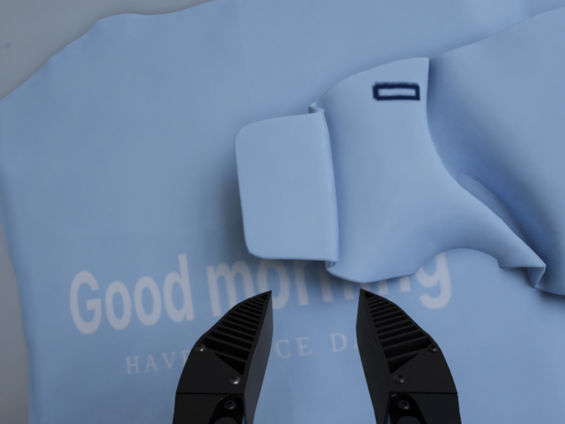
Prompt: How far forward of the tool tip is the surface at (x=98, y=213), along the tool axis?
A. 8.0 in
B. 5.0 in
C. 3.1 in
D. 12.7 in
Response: B

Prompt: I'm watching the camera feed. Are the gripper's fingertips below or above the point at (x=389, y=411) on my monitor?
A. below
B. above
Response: B

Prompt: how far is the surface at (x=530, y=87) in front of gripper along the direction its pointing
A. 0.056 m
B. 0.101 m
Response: B

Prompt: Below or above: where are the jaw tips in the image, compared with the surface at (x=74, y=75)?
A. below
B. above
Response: A

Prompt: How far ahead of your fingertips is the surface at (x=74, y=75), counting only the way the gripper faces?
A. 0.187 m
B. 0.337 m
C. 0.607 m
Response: A

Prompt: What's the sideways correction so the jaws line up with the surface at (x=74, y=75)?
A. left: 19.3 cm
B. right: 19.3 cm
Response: A

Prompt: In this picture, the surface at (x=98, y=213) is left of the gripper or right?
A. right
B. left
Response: B

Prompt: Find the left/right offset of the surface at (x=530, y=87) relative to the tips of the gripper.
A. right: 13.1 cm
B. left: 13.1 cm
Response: A

